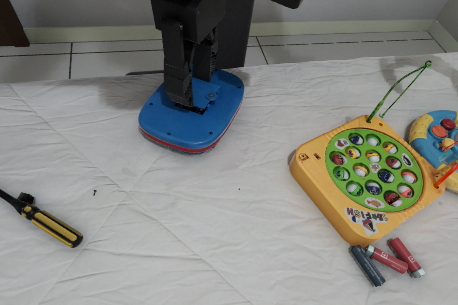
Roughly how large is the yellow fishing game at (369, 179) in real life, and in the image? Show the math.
Physical span ≈ 15.7 cm
Opposite edges: (330, 130), (403, 222)
Span in pixels = √((403 - 330)² + (222 - 130)²) = 117 px
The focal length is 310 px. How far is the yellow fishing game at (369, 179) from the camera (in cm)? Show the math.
Depth = focal length · physical span / span in pixels = 310 · 15.7 / 117 = 41.6 cm
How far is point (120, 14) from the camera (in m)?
1.434
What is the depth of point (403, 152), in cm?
44.4
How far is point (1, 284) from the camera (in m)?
0.323
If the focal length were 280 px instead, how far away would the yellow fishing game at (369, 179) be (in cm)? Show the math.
Depth = focal length · physical span / span in pixels = 280 · 15.7 / 117 = 37.6 cm
